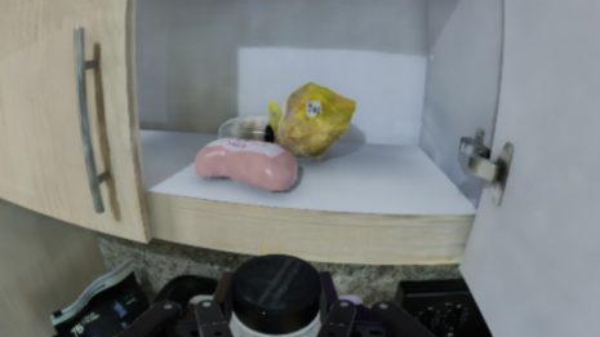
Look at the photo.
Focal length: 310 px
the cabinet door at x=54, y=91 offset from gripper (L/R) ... Left: 27.8 centimeters
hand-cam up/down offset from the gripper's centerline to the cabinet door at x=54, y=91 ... Up: 14.4 centimeters
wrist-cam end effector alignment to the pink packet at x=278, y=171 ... Right: 0.1 centimeters, then up: 4.9 centimeters
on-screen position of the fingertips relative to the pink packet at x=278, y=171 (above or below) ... Below
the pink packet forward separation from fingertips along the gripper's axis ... 16.1 centimeters
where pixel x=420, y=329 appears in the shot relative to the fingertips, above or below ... Below
